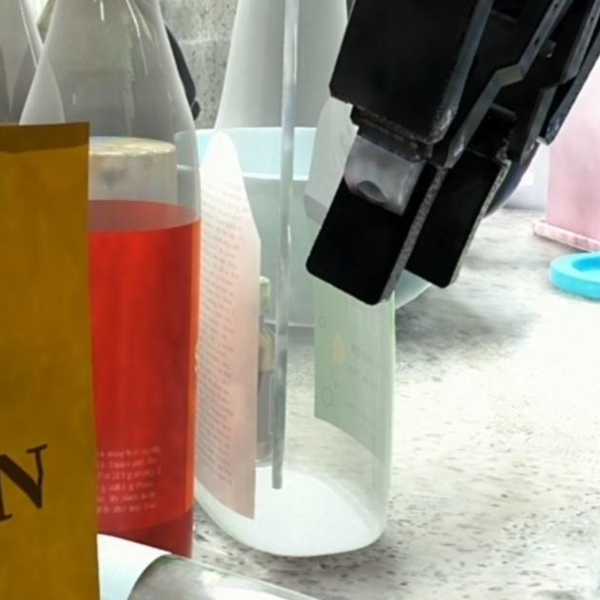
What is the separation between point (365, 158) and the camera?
0.344 m

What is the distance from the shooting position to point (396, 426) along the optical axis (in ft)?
2.199

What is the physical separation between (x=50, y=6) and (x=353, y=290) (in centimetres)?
28.5

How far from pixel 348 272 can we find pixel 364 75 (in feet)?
0.181

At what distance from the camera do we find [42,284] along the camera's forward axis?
1.120ft

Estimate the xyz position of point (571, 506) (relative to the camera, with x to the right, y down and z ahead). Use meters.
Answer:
(0.105, 0.080, 0.579)

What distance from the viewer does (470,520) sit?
561 mm

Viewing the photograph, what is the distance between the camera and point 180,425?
45.8 cm

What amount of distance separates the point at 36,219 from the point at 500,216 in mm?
919

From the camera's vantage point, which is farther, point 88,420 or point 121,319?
point 121,319

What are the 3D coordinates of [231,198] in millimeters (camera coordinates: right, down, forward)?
(-24, -35, 508)

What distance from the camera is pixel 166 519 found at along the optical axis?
460 mm

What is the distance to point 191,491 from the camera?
473 millimetres

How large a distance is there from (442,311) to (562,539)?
0.357m

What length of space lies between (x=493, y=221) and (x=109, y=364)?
0.799 meters

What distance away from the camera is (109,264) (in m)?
0.431

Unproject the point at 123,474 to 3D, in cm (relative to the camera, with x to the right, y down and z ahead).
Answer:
(-5.3, 5.3, 44.8)

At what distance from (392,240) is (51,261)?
81mm

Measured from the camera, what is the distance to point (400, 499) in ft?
1.903
